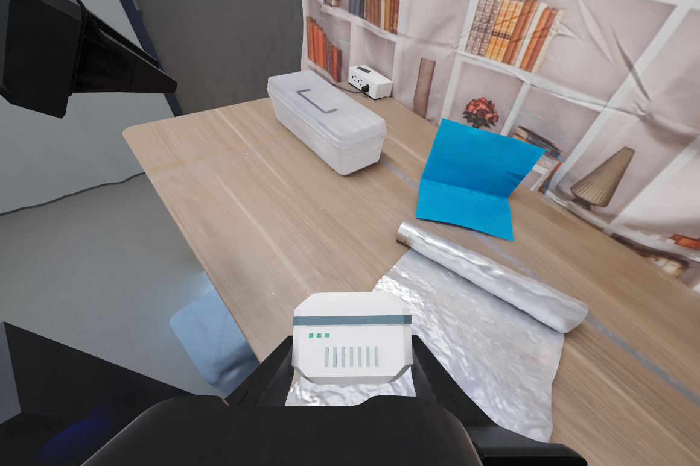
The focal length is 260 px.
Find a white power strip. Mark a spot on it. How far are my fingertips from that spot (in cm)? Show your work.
Where the fingertips would meet: pixel (349, 343), depth ≈ 14.4 cm
White power strip: pixel (370, 79), depth ≈ 83.1 cm
Forward = object depth − fingertip depth = 83.1 − 14.4 = 68.7 cm
Right of the fingertips ≈ 2.0 cm
Down from the fingertips ≈ -60.9 cm
Distance = √(forward² + right² + down²) = √(68.7² + 2.0² + (-60.9)²) = 91.8 cm
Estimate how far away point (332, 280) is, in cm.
45.3
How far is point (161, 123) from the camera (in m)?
0.646
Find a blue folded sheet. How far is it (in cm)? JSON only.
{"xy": [484, 173], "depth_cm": 60.3}
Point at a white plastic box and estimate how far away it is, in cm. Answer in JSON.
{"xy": [332, 127], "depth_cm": 53.6}
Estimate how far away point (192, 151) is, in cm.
60.0
